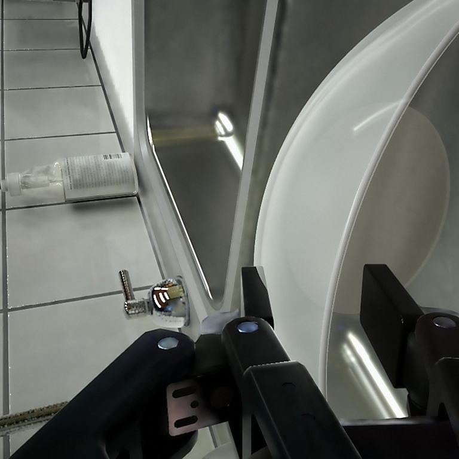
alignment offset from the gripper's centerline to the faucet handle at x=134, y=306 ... 0.115 metres to the left, 0.181 metres down
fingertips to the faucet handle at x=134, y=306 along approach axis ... 0.347 metres
